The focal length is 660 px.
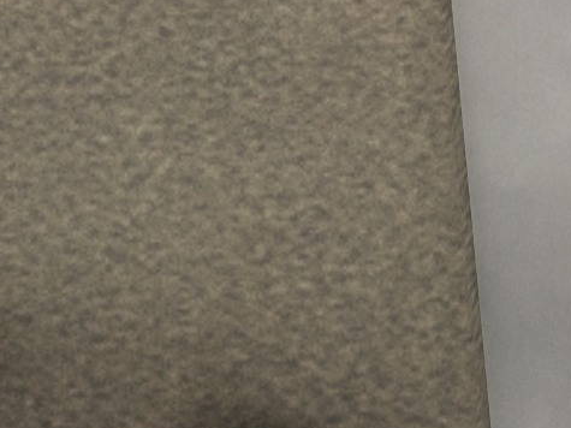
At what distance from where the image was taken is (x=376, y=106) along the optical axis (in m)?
0.160

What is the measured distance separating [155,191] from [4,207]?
1.44 inches

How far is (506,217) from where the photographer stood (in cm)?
20.6

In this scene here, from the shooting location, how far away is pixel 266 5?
0.161m

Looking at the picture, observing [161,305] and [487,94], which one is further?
[487,94]

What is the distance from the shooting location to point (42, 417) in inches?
5.88

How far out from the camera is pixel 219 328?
0.502ft

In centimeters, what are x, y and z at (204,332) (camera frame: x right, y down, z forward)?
(-1.9, 2.8, 15.3)

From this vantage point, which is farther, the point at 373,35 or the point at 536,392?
the point at 536,392

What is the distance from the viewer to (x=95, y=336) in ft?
0.498

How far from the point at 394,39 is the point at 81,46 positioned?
76 millimetres

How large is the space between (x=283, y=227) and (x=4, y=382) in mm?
75

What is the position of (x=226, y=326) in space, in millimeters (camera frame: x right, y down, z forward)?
(-14, 26, 153)

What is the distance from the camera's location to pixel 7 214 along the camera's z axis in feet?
0.504

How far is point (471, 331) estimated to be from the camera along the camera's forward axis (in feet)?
0.515

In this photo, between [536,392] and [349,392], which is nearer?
[349,392]

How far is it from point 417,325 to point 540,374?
70 mm

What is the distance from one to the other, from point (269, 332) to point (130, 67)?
0.237 feet

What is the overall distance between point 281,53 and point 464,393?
92mm

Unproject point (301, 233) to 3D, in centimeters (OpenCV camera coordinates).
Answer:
(0.4, 0.5, 15.6)

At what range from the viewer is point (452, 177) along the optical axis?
0.160 meters
